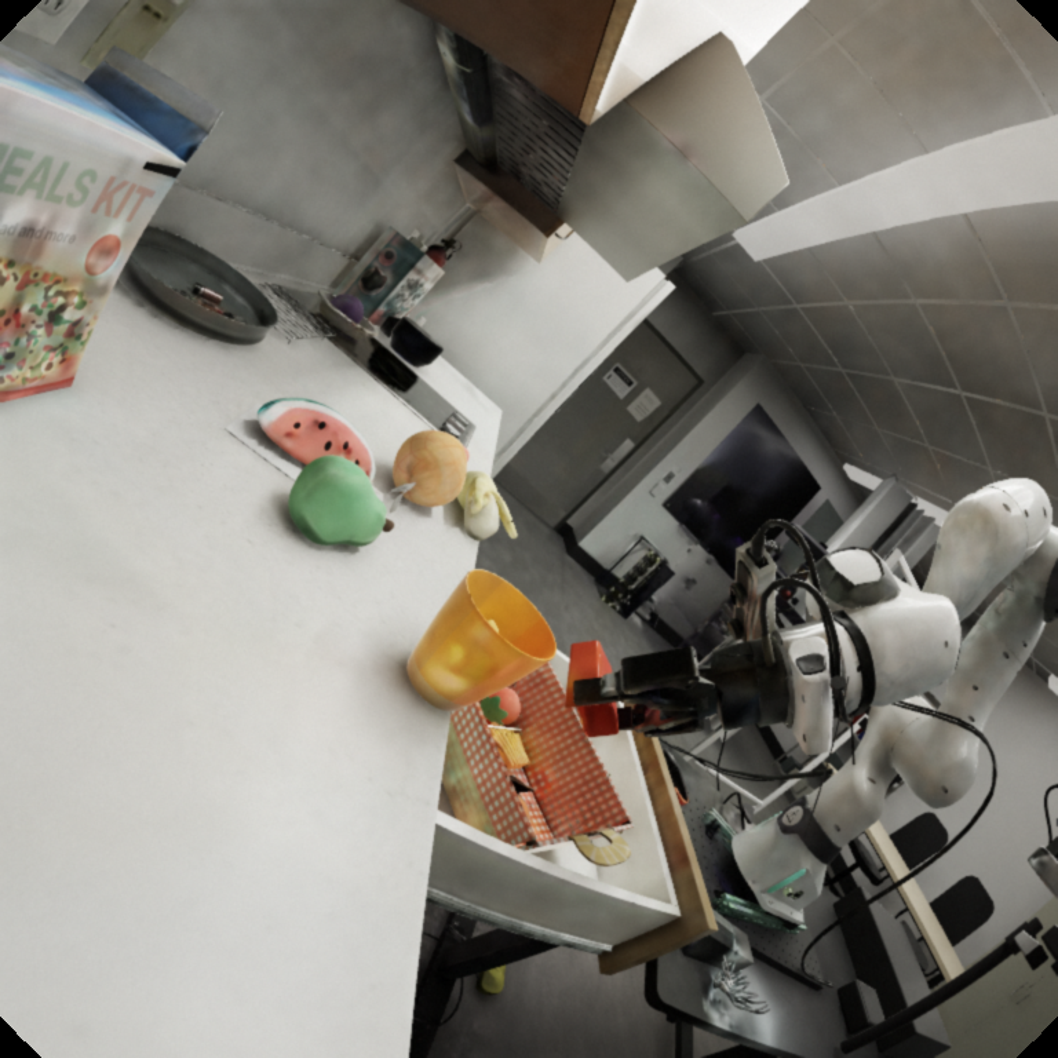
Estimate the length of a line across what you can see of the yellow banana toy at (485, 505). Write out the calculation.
True size ~ 5.2 cm
Edge pixels: (464, 511), (503, 501)
Apparent size = sqrt((503 - 464)**2 + (511 - 501)**2) = 40 px
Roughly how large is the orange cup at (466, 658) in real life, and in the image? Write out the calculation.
True size ~ 10.3 cm
Edge pixels: (425, 700), (527, 598)
Apparent size = sqrt((527 - 425)**2 + (700 - 598)**2) = 144 px
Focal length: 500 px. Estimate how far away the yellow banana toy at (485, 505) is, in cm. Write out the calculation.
Depth = focal length * true size / apparent size = 500 * 5.2 / 40 = 65.0 cm
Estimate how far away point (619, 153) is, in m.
0.629
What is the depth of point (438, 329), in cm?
176.1
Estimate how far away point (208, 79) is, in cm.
31.4
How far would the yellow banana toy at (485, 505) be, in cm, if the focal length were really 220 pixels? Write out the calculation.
Depth = focal length * true size / apparent size = 220 * 5.2 / 40 = 28.6 cm
